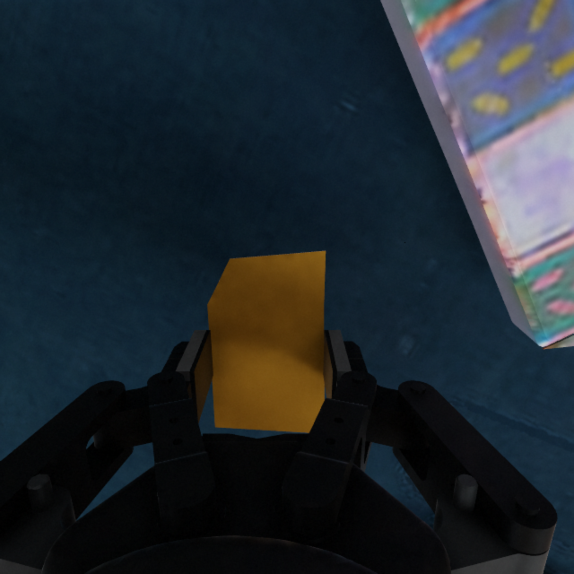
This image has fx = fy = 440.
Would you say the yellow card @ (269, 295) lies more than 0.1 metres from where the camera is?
yes
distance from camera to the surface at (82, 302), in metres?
~0.34 metres
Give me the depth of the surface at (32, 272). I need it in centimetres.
~33 centimetres
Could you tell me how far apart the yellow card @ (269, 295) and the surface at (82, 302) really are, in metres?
~0.22 metres
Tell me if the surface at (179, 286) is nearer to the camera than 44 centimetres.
yes
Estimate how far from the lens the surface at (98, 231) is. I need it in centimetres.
~32 centimetres
